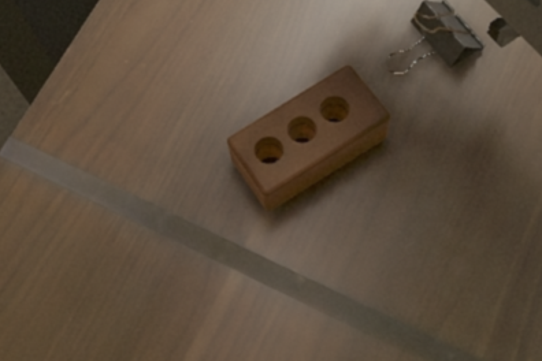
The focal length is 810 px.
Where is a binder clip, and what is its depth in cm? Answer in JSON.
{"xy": [441, 21], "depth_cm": 62.6}
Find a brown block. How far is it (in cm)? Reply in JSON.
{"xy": [279, 133], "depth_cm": 59.1}
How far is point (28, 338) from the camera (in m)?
0.596
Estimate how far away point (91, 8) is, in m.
1.192
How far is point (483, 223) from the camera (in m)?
0.585
